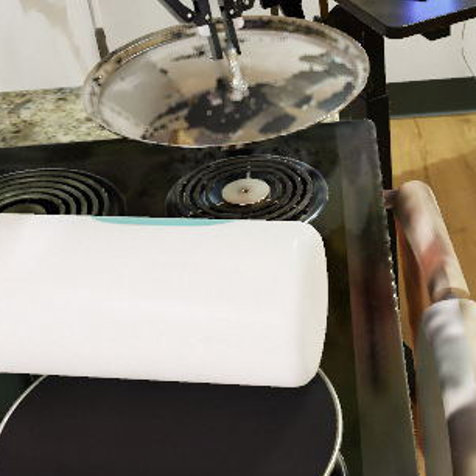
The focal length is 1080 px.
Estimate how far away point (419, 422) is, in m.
1.332
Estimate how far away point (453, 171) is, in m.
2.931
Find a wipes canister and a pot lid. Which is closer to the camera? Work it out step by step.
Wipes canister: pixel (266, 308), depth ≈ 75.5 cm
Pot lid: pixel (321, 63), depth ≈ 120.6 cm
Depths: 75.5 < 120.6
Answer: wipes canister
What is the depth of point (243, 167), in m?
1.186
